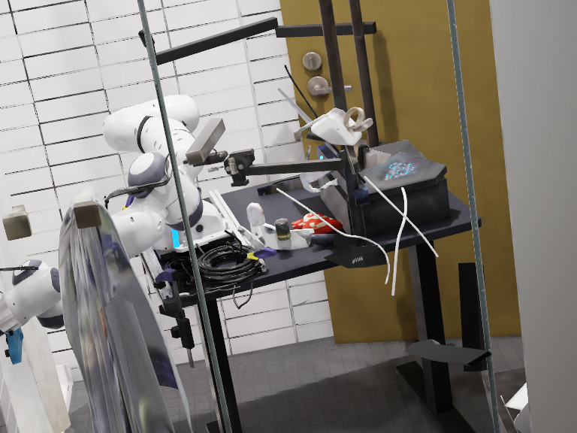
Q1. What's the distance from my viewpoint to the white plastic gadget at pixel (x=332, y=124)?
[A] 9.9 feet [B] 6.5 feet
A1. A

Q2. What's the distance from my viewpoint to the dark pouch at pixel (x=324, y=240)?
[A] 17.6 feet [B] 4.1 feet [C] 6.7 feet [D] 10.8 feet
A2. D

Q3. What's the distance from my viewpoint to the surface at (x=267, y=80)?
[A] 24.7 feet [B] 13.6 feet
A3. B

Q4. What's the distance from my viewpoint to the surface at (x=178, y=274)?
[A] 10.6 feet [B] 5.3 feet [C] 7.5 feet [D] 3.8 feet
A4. A

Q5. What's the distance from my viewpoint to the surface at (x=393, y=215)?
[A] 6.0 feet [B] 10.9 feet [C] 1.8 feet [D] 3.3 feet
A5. B

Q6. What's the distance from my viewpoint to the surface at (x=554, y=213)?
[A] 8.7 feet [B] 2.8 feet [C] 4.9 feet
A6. A

